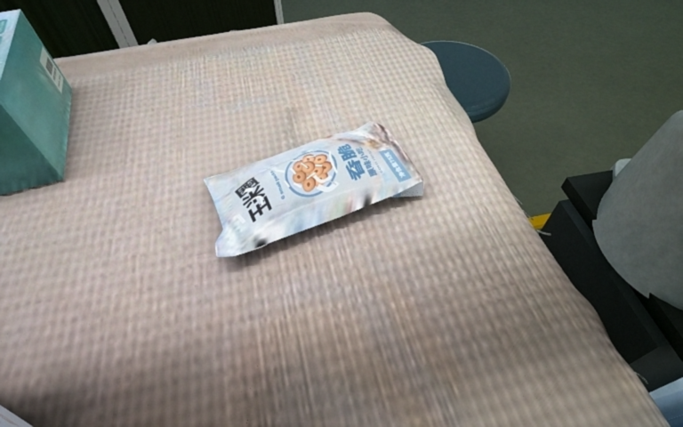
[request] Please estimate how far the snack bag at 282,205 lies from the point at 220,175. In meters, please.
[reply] I get 0.084 m.
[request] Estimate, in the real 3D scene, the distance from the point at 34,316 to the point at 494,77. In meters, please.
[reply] That's roughly 0.937 m.
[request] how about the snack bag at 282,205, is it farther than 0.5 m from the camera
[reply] No
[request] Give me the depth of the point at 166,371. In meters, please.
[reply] 0.290 m or so.
